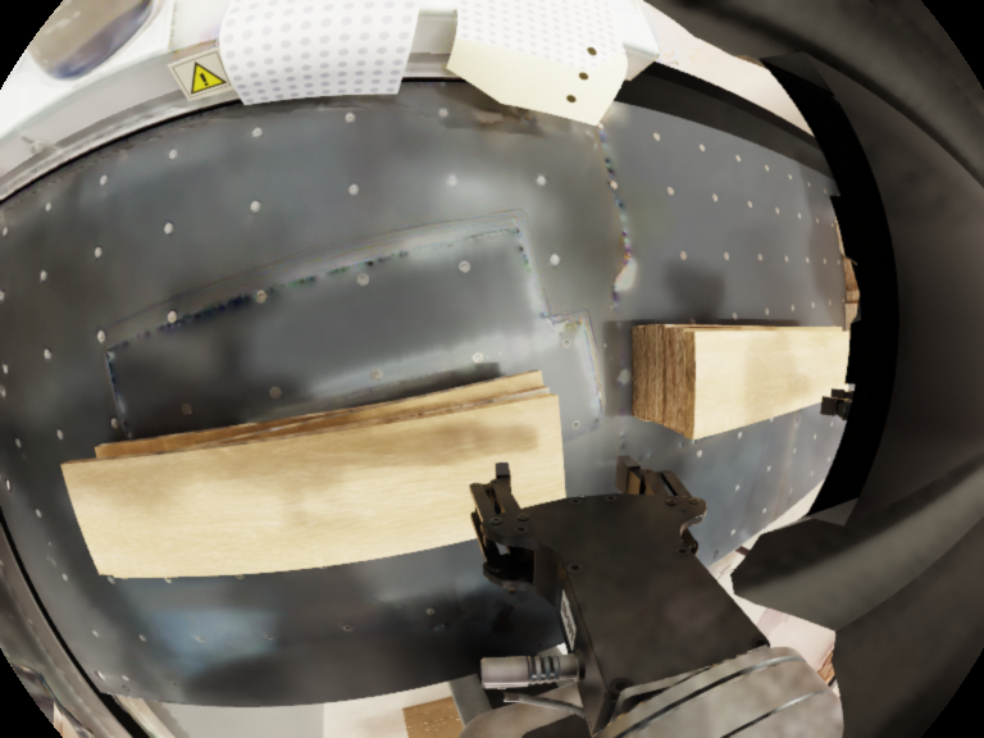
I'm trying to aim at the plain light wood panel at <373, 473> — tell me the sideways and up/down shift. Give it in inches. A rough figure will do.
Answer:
left by 4, down by 0
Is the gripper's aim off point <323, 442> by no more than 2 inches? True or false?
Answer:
false
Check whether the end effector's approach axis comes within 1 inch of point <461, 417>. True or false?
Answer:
false
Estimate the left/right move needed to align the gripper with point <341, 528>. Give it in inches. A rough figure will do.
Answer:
left by 5
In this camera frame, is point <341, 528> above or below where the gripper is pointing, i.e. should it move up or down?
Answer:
down
